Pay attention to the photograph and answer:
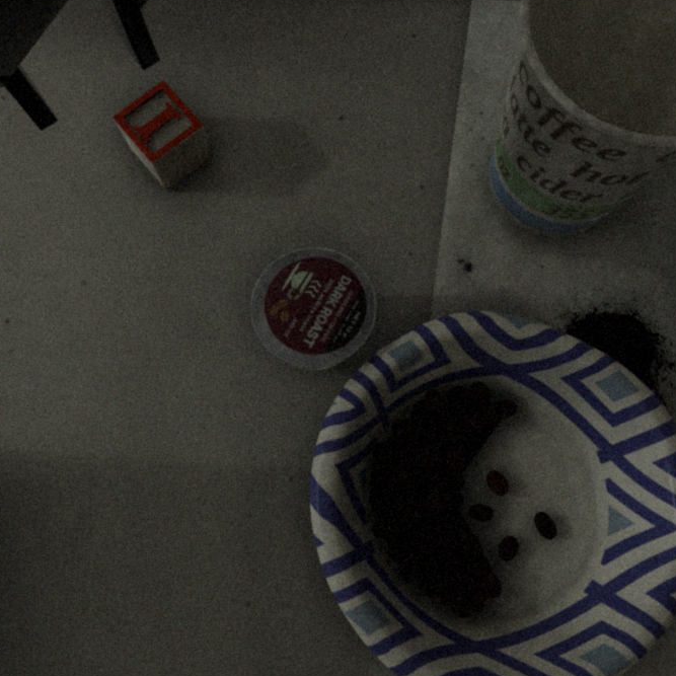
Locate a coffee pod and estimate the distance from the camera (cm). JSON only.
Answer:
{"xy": [291, 303], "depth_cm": 28.2}

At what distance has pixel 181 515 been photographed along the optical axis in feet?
1.011

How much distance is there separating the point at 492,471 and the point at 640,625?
80mm

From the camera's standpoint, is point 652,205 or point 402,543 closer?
point 402,543

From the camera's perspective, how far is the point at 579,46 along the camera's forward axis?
0.301 metres

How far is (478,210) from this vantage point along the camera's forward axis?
0.340 meters

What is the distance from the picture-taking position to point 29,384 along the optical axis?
12.62 inches

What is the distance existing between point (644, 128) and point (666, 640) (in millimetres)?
221

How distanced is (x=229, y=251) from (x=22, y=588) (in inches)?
6.82

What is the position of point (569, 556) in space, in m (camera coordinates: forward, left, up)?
(0.300, -0.098, -0.093)

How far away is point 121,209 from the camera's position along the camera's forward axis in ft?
1.116

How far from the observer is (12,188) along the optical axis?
0.342 m

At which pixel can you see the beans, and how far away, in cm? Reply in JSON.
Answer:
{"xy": [474, 567], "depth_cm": 28.8}

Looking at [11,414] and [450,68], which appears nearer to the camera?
[11,414]

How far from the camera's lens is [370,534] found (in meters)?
0.290

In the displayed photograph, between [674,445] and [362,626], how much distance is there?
5.54 inches

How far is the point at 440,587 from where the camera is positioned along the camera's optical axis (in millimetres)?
284

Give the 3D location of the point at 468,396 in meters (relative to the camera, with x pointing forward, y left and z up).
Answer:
(0.302, -0.056, -0.025)

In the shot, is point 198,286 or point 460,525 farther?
point 198,286
